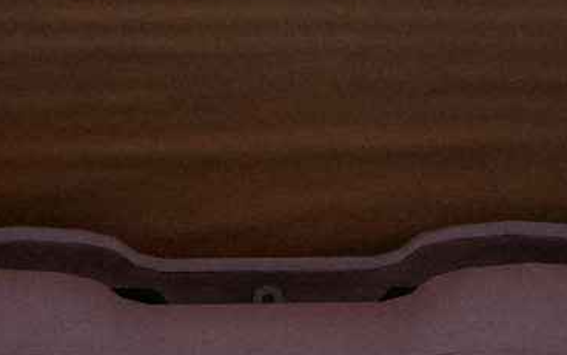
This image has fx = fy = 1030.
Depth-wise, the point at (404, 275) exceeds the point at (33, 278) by 0.02 m.
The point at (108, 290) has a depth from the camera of 0.11 m.
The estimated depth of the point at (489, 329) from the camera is 0.10 m.
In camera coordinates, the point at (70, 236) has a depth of 0.12 m.
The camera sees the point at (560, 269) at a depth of 0.11 m.
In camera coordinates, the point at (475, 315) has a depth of 0.10 m.
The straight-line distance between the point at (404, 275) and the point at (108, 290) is 0.04 m.
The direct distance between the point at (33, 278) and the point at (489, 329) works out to 0.05 m.
